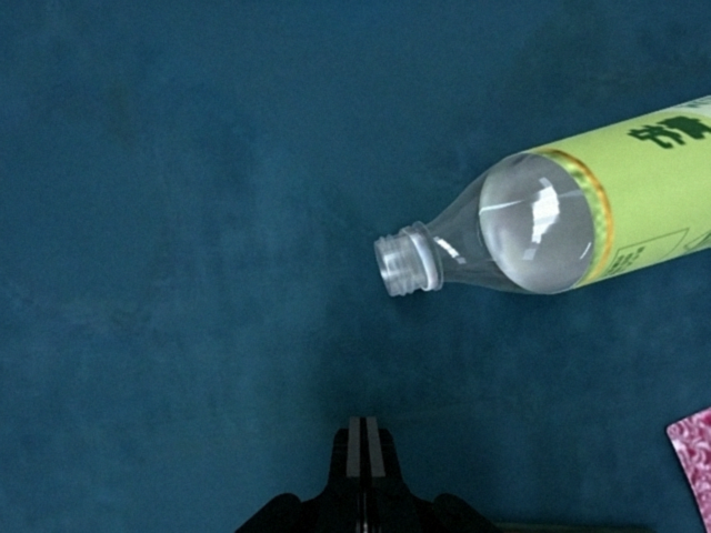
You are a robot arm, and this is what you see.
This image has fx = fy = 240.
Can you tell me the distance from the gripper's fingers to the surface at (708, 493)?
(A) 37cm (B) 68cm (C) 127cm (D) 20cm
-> D
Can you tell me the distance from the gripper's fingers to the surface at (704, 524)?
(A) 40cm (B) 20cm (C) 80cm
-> B
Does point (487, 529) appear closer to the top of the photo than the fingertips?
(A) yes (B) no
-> B
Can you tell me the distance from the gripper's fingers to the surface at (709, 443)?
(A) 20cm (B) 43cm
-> A
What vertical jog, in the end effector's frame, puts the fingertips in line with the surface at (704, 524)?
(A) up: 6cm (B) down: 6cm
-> B
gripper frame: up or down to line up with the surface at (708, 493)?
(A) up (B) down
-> B
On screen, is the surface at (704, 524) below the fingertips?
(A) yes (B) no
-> A
